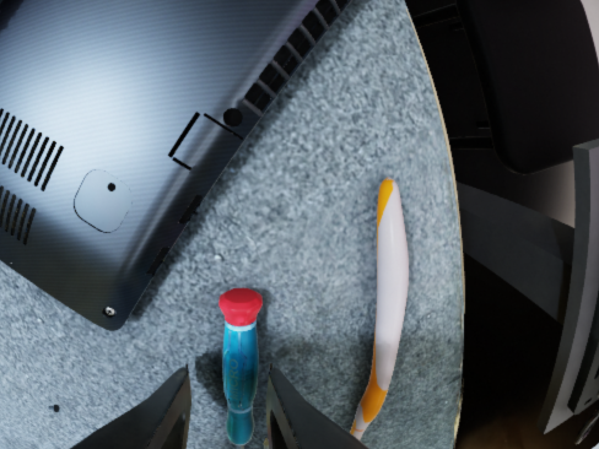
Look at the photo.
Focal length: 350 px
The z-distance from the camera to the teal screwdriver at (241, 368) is 125 millimeters.
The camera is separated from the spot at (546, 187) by 1010 millimeters.
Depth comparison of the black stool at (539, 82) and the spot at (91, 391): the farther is the black stool at (539, 82).
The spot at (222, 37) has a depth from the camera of 88 millimeters.
